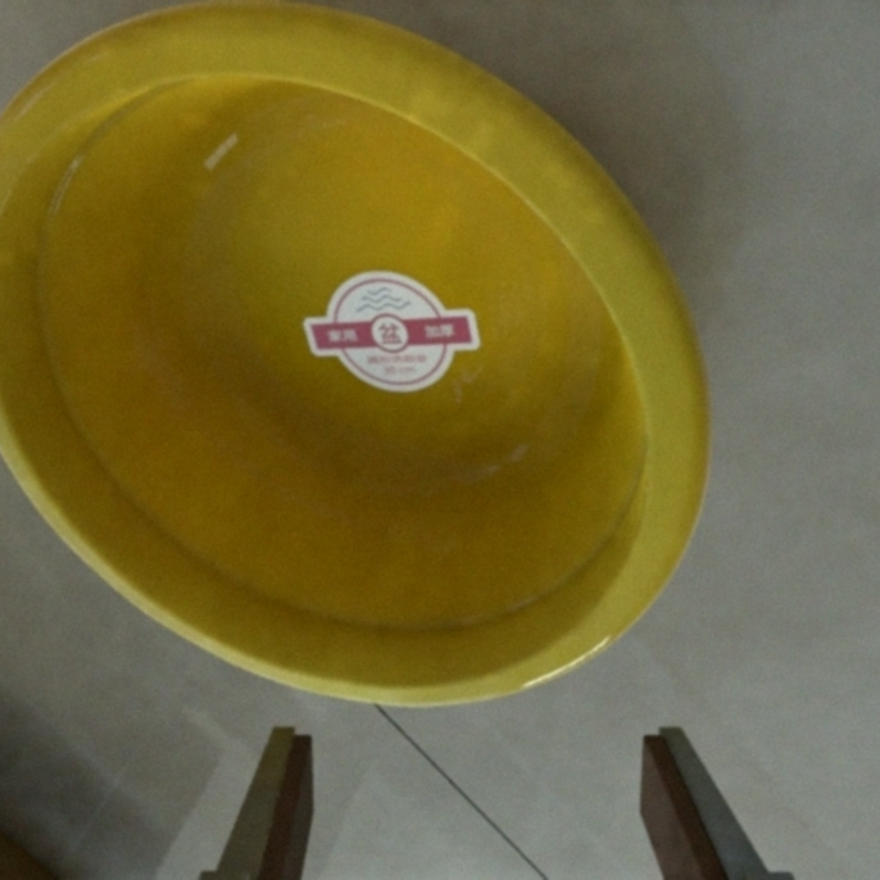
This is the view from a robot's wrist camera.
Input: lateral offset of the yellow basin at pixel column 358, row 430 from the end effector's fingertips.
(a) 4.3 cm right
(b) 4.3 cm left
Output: b
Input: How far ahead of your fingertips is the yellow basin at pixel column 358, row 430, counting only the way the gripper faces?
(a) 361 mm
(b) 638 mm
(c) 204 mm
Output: a
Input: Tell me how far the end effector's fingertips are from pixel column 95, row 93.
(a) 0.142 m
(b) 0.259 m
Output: b
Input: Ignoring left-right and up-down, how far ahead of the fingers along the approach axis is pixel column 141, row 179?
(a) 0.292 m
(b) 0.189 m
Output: a
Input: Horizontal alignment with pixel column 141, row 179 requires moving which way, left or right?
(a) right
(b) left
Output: b
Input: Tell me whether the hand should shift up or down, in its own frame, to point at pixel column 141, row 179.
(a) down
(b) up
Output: b
